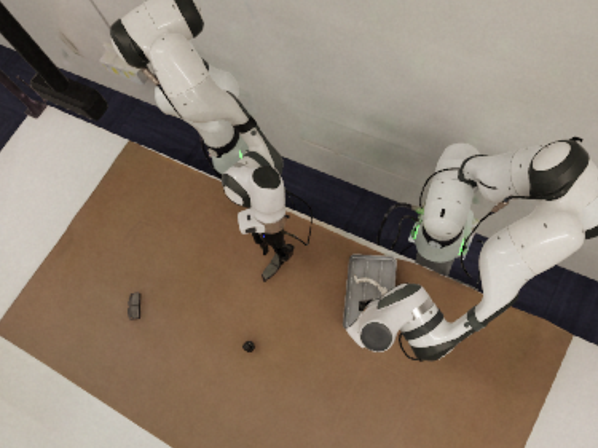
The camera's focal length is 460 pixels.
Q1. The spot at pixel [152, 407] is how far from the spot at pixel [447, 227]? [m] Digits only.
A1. 0.98

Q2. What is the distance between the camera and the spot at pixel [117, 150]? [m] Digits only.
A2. 1.77

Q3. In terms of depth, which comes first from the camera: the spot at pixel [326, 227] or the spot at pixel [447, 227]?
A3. spot at pixel [447, 227]

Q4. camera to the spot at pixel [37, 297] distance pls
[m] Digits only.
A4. 1.54

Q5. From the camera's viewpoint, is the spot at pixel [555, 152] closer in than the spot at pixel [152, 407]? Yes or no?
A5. yes

